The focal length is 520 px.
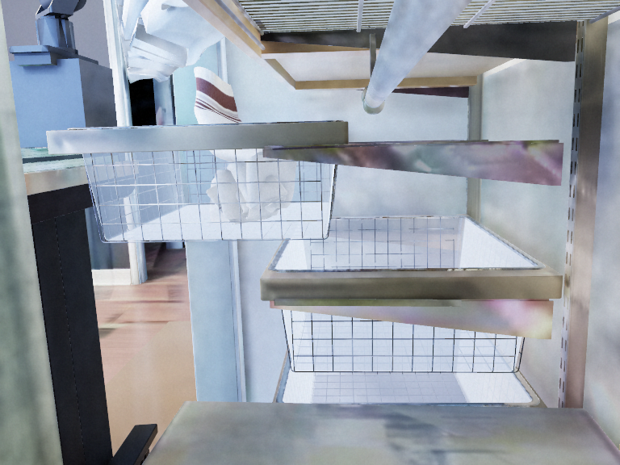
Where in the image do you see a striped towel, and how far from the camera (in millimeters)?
(219, 94), 986 millimeters

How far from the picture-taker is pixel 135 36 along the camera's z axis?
1.016 m

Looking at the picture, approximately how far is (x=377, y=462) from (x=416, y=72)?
2.677 ft

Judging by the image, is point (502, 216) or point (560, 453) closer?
point (560, 453)

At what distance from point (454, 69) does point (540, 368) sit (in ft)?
2.026

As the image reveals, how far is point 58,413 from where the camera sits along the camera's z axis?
1.085 meters

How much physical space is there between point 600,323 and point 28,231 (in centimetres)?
70.7

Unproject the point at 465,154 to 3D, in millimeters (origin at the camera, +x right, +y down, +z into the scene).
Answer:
(213, -107, 717)

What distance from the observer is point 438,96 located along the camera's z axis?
1.330 metres

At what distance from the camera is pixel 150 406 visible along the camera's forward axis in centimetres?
178.6

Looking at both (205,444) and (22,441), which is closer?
(22,441)

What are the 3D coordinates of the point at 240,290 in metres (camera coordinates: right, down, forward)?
(-0.192, 0.161, 1.456)

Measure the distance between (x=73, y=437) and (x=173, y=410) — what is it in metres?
0.634

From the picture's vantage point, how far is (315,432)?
686 mm

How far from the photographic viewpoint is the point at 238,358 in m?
1.442

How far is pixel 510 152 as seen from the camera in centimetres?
71.2

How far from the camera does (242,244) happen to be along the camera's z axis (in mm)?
1432

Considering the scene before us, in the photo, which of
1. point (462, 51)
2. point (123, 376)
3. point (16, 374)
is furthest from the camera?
point (123, 376)

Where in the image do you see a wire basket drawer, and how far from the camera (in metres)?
(133,186), 0.819 metres
